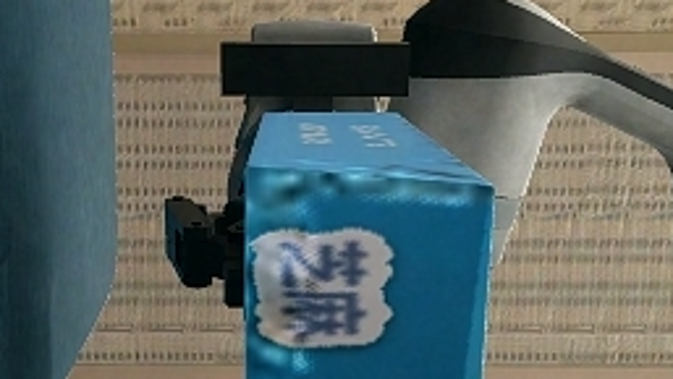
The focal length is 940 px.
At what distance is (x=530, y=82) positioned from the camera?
0.54 metres

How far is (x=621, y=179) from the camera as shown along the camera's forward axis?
1409 millimetres

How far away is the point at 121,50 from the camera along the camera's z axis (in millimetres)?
1346

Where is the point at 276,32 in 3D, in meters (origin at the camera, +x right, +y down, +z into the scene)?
(-0.031, -0.078, 0.473)

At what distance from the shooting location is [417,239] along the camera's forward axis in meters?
0.19

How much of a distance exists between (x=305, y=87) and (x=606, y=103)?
20.4 cm

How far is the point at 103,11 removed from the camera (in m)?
0.89

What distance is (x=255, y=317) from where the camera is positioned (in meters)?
0.19

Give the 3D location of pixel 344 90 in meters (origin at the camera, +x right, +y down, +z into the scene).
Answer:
(0.003, -0.047, 0.453)

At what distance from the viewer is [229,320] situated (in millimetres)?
1394

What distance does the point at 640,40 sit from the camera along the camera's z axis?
138.1cm

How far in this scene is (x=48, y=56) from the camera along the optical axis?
67.1 centimetres

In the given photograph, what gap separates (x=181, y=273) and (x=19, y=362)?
0.28 m

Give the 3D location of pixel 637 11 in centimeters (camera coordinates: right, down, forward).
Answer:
(42.1, -24.9, 136.2)
